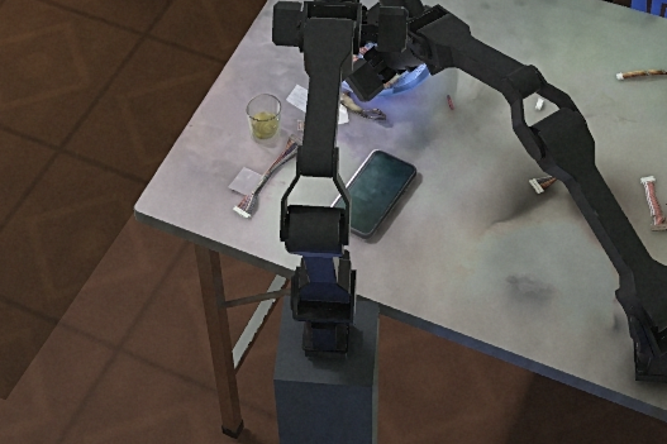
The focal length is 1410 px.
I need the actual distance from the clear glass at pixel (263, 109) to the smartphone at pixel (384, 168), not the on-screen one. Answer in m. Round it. Approximately 0.2m.
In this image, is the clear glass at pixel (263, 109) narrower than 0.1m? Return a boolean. True
